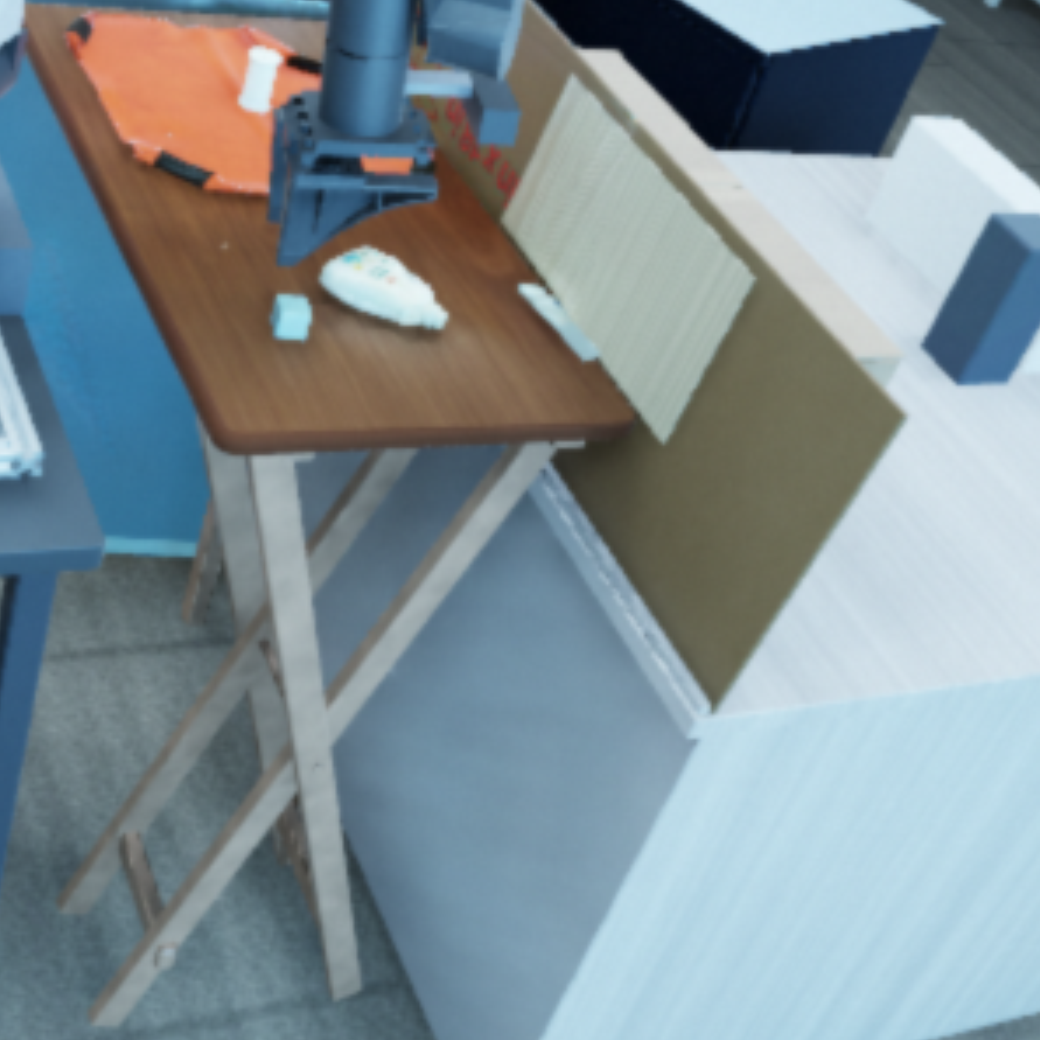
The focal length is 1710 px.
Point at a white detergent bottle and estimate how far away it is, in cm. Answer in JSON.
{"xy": [386, 285], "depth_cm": 128.5}
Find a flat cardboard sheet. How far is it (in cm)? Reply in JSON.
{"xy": [695, 516], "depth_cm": 123.6}
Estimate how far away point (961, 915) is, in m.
1.633
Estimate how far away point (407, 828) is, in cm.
168.7
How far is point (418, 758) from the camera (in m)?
1.660
